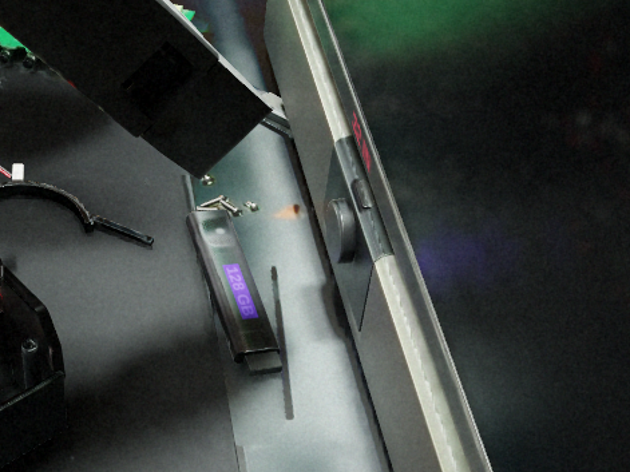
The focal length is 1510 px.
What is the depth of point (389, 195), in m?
0.56
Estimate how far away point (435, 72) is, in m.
0.49
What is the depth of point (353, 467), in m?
0.60
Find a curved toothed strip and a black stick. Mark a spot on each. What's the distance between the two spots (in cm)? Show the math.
Curved toothed strip: at (87, 219), depth ≈ 68.3 cm
Black stick: at (258, 360), depth ≈ 63.5 cm
Difference across the image ≈ 9.7 cm
Depth difference = 68.3 − 63.5 = 4.8 cm
Total distance = √(difference across the image² + depth difference²) = √(9.7² + 4.8²) = 10.8 cm
